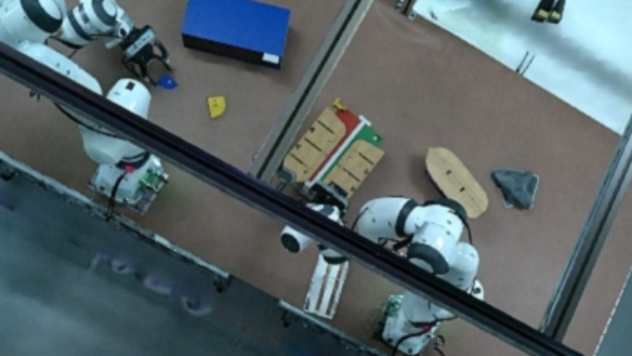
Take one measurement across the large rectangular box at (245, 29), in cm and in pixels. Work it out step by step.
Real span ≈ 33.1 cm
Edges: (185, 15), (286, 39)
Apparent span = sqrt((286 - 185)^2 + (39 - 15)^2) = 104 px
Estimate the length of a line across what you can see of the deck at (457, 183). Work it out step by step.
Real span ≈ 29.3 cm
Edges: (429, 148), (481, 213)
Apparent span = sqrt((481 - 429)^2 + (213 - 148)^2) = 83 px
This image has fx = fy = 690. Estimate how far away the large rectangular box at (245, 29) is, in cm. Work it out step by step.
Distance = focal length * real span / apparent span = 690 * 33.1 / 104 = 219.6 cm
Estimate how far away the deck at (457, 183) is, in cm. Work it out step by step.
Distance = focal length * real span / apparent span = 690 * 29.3 / 83 = 243.6 cm
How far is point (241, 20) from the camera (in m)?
2.309
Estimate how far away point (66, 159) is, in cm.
222.0
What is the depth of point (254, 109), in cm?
238.5
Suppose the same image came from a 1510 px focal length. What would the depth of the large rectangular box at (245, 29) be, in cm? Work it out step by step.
Distance = focal length * real span / apparent span = 1510 * 33.1 / 104 = 480.6 cm
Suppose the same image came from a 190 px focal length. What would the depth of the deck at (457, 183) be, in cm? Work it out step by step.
Distance = focal length * real span / apparent span = 190 * 29.3 / 83 = 67.1 cm
